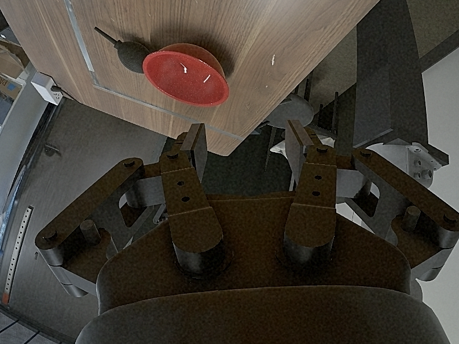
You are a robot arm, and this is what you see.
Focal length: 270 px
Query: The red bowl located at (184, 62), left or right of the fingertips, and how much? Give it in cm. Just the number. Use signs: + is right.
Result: -10.7
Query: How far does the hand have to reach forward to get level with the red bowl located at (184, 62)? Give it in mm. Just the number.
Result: 375
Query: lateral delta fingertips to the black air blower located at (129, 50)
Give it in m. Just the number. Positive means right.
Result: -0.203
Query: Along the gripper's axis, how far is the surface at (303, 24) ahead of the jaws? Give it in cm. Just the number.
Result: 23.9
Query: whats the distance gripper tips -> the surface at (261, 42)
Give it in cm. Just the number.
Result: 29.2
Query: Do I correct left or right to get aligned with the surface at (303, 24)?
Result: right
